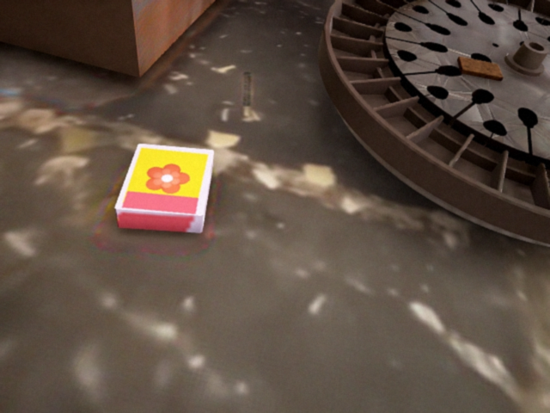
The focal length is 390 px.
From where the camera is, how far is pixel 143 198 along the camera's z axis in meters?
0.13

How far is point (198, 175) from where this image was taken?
14.1 cm

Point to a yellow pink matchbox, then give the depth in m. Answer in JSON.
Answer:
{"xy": [154, 172], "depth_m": 0.139}

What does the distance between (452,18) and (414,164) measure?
0.380 ft

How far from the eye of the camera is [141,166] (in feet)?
0.46

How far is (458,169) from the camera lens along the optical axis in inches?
5.56

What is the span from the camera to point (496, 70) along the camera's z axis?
6.60 inches

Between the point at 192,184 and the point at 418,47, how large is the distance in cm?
11.9

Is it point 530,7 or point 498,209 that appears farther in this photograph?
point 530,7

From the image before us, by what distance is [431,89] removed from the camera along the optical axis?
15.9 cm

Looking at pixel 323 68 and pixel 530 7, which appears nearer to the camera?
pixel 323 68

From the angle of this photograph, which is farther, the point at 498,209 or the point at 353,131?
the point at 353,131

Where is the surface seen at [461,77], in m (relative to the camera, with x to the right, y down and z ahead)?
(0.079, -0.054, 0.164)

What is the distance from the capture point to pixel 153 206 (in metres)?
0.13

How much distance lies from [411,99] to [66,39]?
0.16 meters

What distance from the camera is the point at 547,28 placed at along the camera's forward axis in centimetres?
20.6

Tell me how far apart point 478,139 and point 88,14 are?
173mm

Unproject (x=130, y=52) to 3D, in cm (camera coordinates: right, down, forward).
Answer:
(-6.7, -7.1, 18.0)
